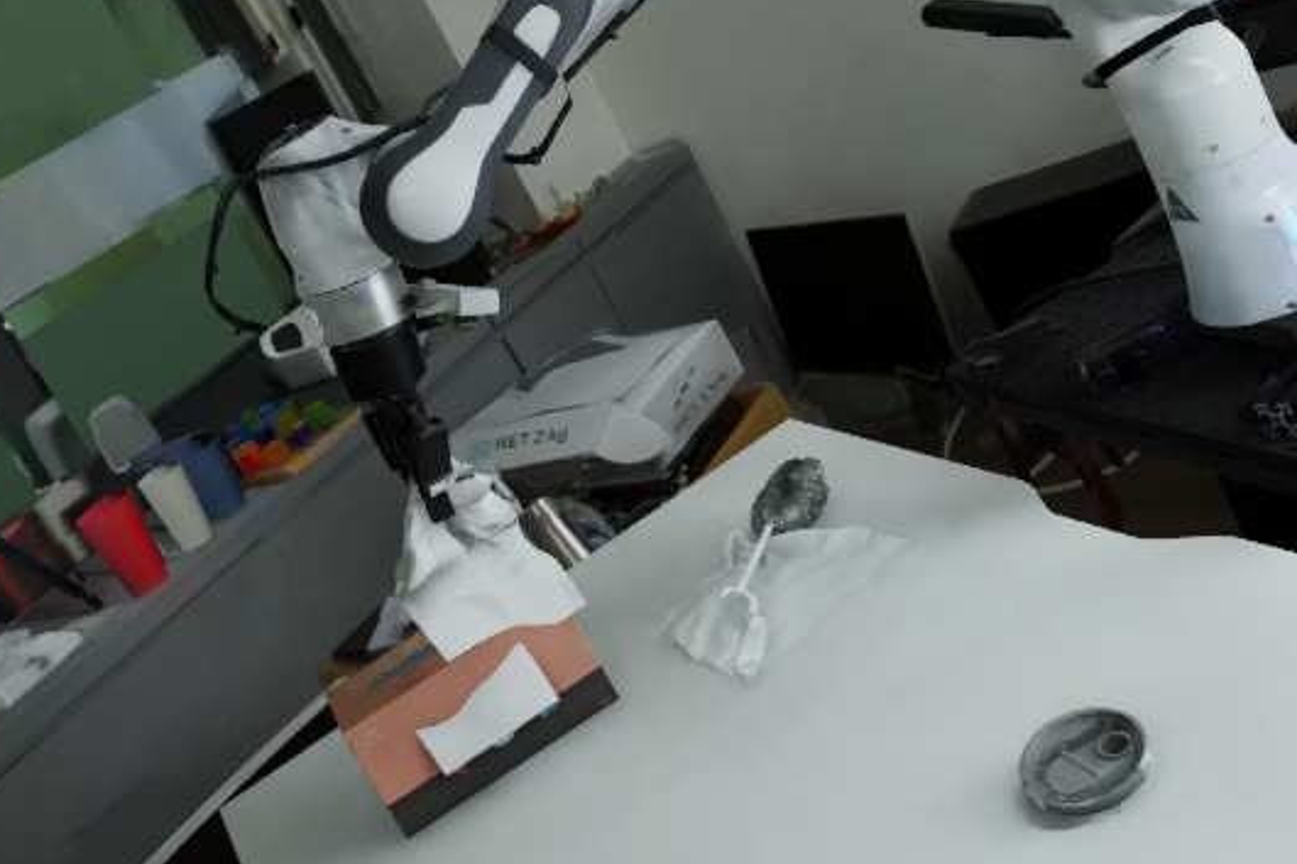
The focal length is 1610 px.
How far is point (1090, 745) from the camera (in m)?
1.100
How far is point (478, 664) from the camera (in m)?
1.483
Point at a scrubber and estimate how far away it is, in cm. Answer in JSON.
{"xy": [796, 493], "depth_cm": 164.0}
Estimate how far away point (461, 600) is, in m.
1.399
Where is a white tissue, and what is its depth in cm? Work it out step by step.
Pixel: (475, 586)
Endpoints: (408, 495), (513, 626)
Size in pixels = √((513 - 408)² + (626 - 495)²) = 168 px
Real size ≈ 14.7 cm
Distance = focal length × real size / size in pixels = 1610 × 14.7 / 168 = 140.9 cm
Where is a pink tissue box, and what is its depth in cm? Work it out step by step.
Pixel: (365, 713)
Endpoints: (362, 768), (579, 628)
Size in pixels = √((579 - 362)² + (768 - 628)²) = 258 px
Real size ≈ 23.5 cm
Distance = focal length × real size / size in pixels = 1610 × 23.5 / 258 = 146.6 cm
